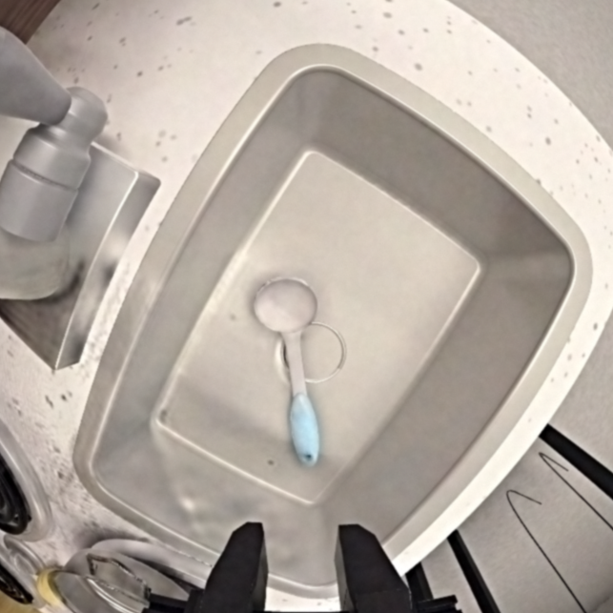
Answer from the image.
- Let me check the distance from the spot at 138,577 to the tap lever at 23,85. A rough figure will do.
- 18 centimetres
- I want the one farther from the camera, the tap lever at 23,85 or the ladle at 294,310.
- The ladle
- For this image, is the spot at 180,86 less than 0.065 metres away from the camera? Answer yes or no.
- No
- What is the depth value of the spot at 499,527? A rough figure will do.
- 86 centimetres
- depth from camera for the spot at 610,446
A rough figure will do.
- 82 centimetres
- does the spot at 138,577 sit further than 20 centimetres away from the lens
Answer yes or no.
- No
